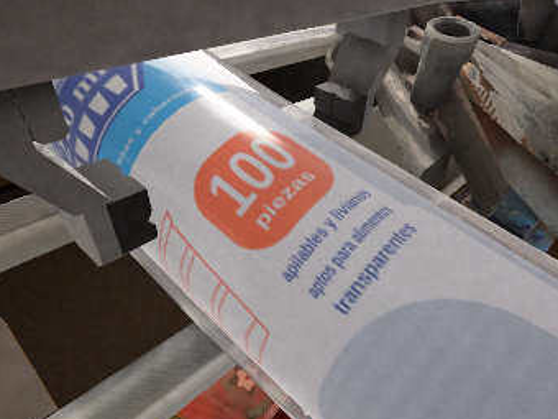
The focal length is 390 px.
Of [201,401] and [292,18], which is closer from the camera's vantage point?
[292,18]

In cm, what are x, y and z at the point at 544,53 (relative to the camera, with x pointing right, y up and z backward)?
(18.1, 10.6, -24.9)

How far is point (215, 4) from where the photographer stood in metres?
0.07

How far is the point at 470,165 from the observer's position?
0.21 m

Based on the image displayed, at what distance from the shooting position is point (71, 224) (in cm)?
9.7

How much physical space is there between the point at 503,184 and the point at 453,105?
2.25 inches

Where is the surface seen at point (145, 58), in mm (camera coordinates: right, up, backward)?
(-22, 25, -71)

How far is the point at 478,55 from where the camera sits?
233 millimetres

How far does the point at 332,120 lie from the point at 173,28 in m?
0.09

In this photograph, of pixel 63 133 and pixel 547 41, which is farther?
pixel 547 41

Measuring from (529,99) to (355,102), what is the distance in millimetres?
125

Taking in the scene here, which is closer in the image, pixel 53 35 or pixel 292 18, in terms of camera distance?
pixel 53 35

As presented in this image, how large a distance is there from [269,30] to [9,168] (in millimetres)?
55

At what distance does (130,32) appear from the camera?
0.216ft

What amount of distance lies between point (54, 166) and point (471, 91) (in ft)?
0.85

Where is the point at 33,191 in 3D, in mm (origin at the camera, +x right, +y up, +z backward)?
(-43, 3, -75)

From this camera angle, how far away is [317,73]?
0.75 metres

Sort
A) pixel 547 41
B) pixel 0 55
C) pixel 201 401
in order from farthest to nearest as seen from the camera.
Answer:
pixel 201 401 → pixel 547 41 → pixel 0 55

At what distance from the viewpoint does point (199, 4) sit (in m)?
0.07

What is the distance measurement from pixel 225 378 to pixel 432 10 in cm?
40.2

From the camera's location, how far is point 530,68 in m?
0.20

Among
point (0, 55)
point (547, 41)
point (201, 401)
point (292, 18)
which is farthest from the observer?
point (201, 401)

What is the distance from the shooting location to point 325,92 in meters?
0.14
